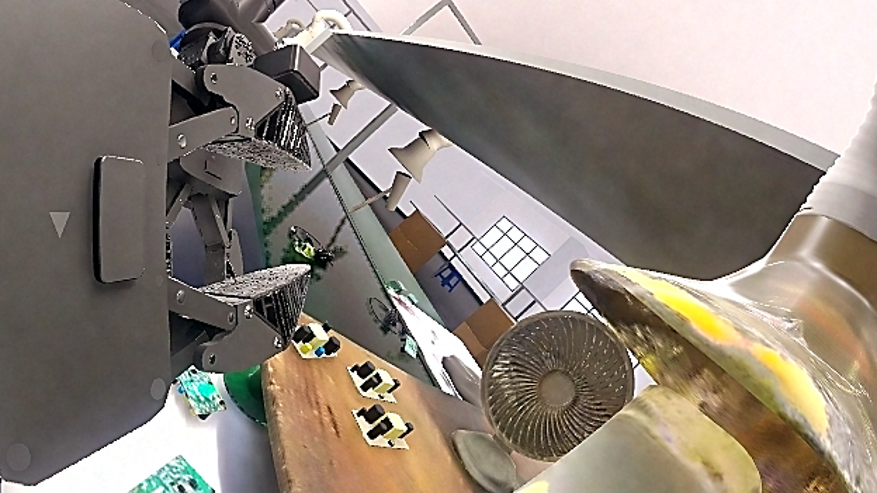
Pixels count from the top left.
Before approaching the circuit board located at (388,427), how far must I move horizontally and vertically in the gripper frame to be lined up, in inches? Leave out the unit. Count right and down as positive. [0.7, 6.5]
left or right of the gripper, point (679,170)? right
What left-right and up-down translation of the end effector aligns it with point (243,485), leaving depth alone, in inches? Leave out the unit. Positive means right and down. [-3.1, 7.7]
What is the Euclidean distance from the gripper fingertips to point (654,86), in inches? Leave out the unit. 12.3
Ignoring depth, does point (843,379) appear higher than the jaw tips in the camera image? nope
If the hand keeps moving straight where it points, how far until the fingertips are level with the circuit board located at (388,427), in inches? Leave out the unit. 4.0
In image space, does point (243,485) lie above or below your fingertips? below
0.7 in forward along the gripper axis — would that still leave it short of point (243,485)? yep
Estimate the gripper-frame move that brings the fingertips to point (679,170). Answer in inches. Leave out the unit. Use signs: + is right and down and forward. [11.2, -1.8, 7.5]
